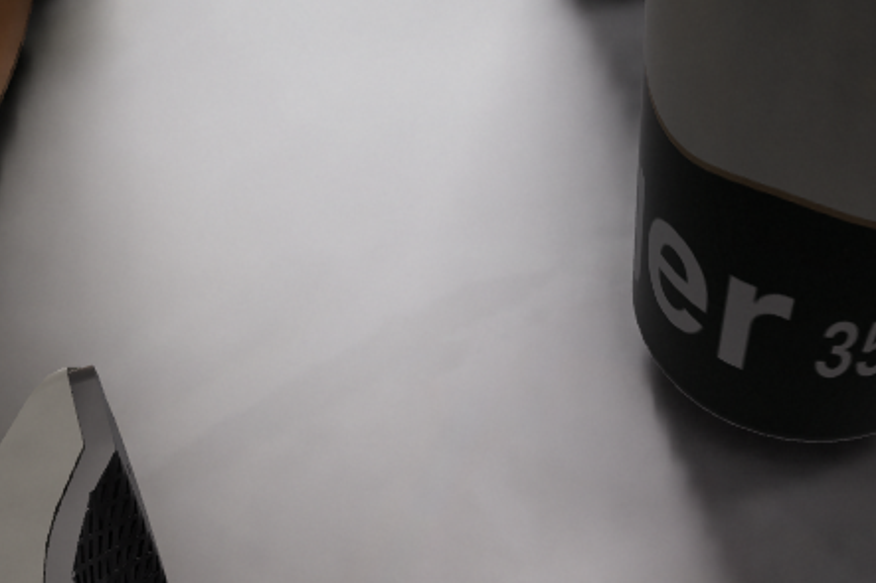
I wonder which is closer to the gripper fingertips, the surface at (x=621, y=461) or the surface at (x=653, y=125).

The surface at (x=653, y=125)

